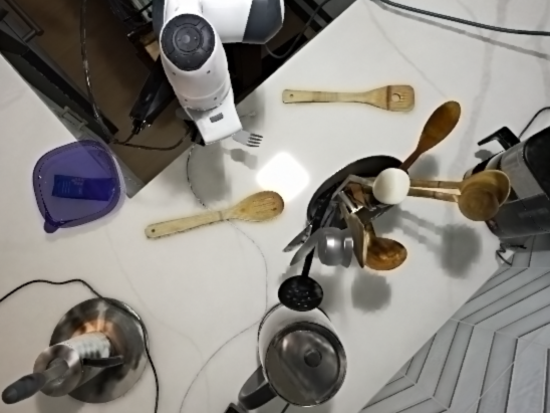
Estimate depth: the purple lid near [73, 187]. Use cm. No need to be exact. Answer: About 95 cm
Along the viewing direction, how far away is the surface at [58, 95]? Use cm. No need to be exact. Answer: About 142 cm
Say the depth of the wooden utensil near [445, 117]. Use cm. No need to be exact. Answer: About 81 cm
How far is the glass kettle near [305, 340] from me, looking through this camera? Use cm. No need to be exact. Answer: About 75 cm
